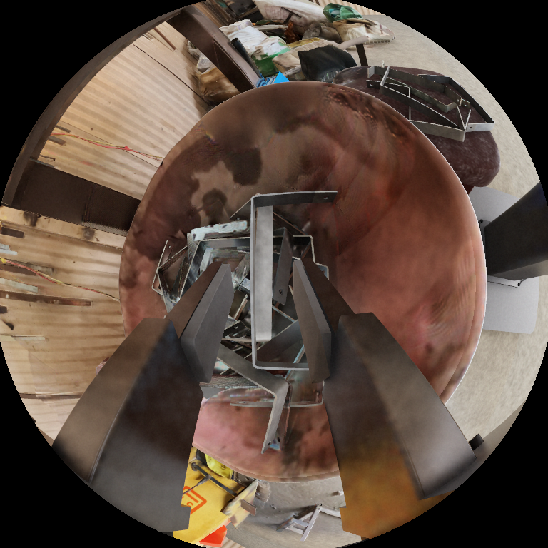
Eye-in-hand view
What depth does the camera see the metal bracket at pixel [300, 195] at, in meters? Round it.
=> 0.16 m.
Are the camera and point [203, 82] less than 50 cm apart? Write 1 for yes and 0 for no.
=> 0
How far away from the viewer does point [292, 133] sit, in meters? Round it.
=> 0.16 m.
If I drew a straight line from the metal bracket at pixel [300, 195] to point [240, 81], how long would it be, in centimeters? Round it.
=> 62 cm.
